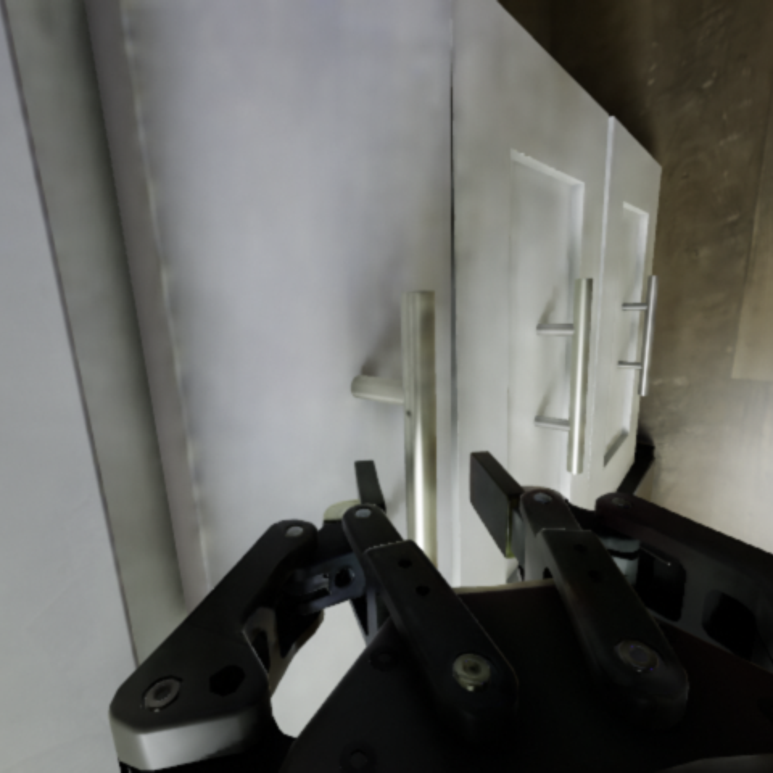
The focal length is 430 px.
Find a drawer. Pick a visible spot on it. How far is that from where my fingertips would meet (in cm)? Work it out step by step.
Where the fingertips would meet: pixel (422, 478), depth ≈ 16.6 cm
Drawer: pixel (625, 269), depth ≈ 55.0 cm
Forward = object depth − fingertip depth = 55.0 − 16.6 = 38.4 cm
Right of the fingertips ≈ 31.7 cm
Down from the fingertips ≈ -18.6 cm
Distance = √(forward² + right² + down²) = √(38.4² + 31.7² + (-18.6)²) = 53.2 cm
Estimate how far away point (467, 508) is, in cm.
26.1
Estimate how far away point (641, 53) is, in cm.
68.6
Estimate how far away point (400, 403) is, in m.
0.16
